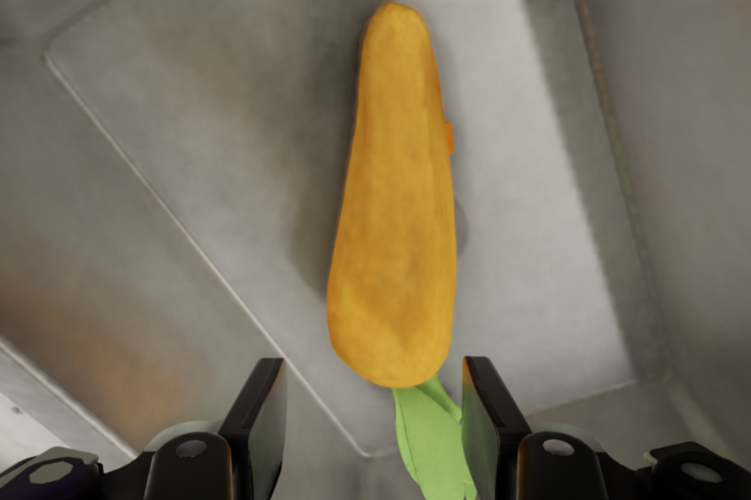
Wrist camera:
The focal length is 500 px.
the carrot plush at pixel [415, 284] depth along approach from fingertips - 1.6 cm
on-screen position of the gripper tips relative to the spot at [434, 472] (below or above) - Above
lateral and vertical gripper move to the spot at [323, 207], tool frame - Left by 1.7 cm and up by 4.3 cm
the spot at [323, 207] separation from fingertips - 6.7 cm
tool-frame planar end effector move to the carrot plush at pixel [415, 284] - Right by 1.2 cm and up by 2.4 cm
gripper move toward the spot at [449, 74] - Right by 2.2 cm, up by 8.2 cm and forward by 3.2 cm
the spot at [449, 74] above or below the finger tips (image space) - Above
